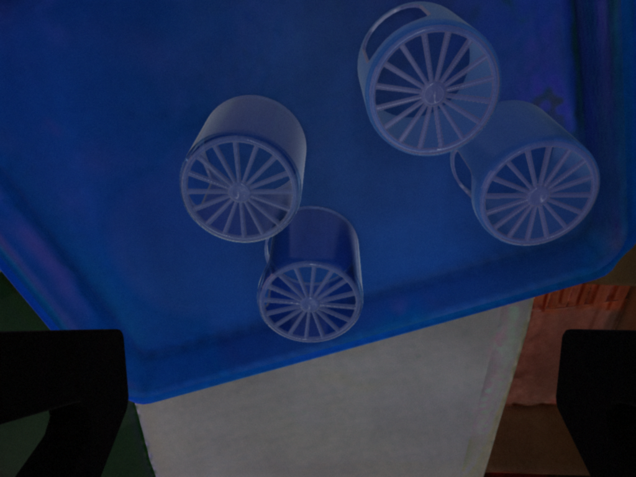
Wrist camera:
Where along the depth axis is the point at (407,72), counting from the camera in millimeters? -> 246
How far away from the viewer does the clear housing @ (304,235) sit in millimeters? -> 258
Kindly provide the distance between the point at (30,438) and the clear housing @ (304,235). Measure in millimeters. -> 427
